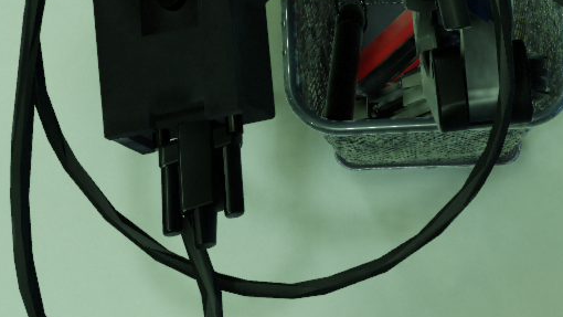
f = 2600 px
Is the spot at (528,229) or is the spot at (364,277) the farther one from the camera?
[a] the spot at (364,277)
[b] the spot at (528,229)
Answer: b
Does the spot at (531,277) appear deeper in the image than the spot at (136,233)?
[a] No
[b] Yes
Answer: b
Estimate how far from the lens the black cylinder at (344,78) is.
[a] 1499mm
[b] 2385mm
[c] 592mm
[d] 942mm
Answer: d
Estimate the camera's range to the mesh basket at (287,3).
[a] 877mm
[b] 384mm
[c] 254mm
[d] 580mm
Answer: a
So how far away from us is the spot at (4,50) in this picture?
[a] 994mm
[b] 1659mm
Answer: a
